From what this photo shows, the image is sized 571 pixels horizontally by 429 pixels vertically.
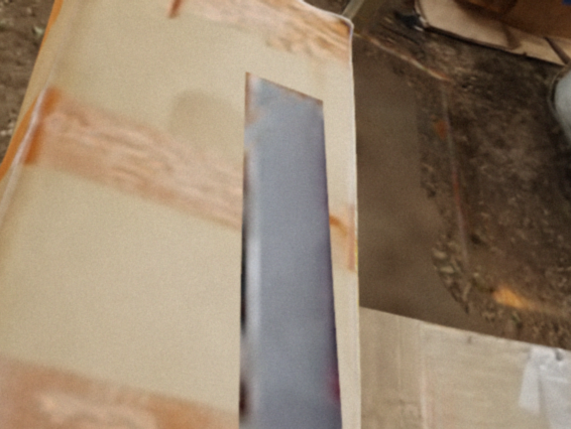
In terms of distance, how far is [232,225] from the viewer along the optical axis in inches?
11.61

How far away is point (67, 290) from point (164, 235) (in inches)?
1.96

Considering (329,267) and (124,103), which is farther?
(124,103)

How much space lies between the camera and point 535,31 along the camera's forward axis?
1255 mm

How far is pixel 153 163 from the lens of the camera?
0.292 metres

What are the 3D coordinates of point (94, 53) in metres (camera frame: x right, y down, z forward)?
(-0.098, -0.083, 0.309)

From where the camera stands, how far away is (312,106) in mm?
134

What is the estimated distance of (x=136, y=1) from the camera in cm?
34.1

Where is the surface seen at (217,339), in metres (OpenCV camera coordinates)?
(-0.030, 0.054, 0.263)

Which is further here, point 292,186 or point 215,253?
point 215,253

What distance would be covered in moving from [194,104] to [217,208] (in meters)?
0.063

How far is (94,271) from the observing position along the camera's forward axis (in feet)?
0.830

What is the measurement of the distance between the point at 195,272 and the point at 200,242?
1.6 centimetres

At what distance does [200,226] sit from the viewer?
287mm

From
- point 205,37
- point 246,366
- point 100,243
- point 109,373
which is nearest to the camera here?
point 246,366

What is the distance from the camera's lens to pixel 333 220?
0.326 metres

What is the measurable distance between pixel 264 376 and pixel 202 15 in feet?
0.952
